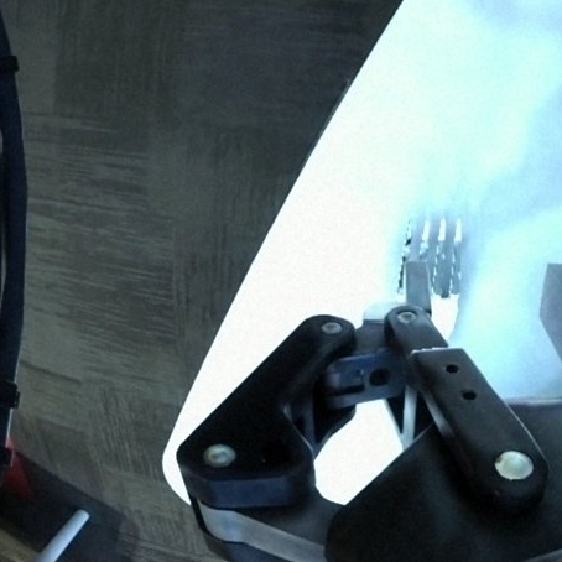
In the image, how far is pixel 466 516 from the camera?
67mm

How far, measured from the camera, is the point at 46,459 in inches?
52.55

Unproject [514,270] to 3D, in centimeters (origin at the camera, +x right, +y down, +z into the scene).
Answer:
(9.4, -0.3, 18.8)

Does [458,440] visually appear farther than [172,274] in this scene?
No

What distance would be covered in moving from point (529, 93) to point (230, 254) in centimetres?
78.2

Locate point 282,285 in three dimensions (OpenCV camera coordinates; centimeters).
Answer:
(0.1, 0.2, 21.1)

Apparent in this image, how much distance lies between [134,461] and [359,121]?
1.251 m

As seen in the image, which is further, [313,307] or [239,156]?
[239,156]

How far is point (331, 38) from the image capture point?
72.5 centimetres

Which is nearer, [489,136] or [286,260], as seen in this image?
[489,136]

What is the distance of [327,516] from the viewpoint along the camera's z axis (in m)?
0.079

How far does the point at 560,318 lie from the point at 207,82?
2.538 feet

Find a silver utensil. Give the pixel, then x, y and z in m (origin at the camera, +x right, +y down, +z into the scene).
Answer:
(441,317), at (0.065, 0.016, 0.200)

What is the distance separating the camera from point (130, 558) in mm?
1481

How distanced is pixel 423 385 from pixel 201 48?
810 millimetres

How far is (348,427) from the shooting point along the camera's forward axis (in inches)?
9.36

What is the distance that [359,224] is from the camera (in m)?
0.193

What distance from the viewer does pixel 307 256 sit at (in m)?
0.203
